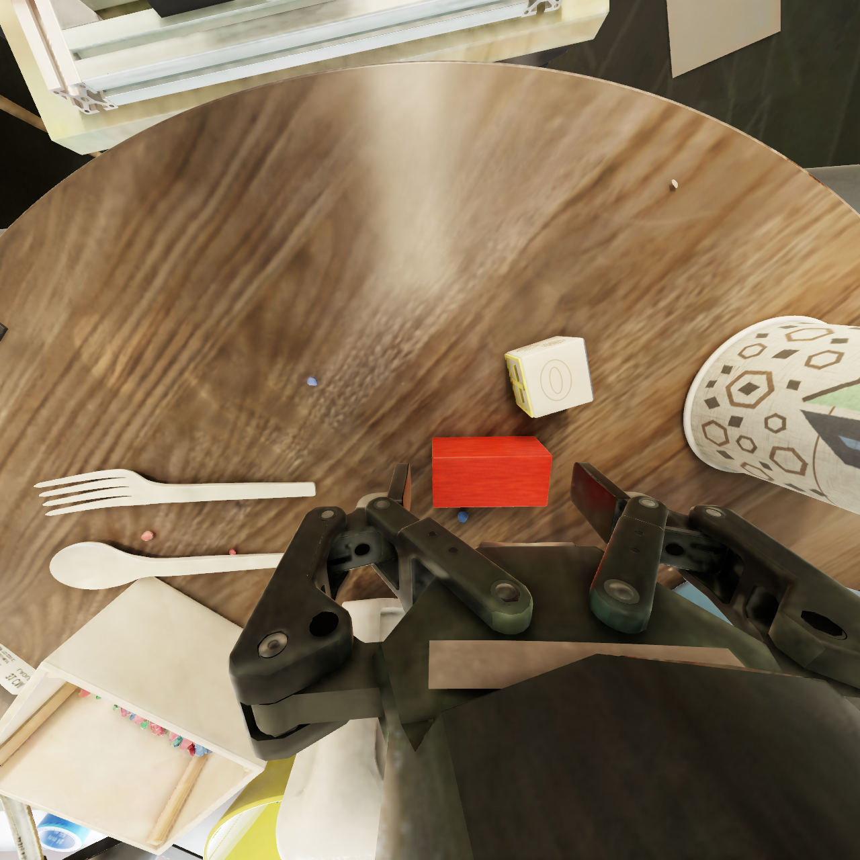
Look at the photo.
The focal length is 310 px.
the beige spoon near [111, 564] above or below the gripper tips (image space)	below
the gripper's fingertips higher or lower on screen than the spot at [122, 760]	higher
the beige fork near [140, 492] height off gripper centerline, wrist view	0.9 inches down
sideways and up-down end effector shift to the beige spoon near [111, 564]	9.8 inches to the left and 3.1 inches down
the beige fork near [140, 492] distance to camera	7.6 inches
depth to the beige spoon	8.3 inches
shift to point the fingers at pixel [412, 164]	1.5 inches to the left and 5.7 inches up
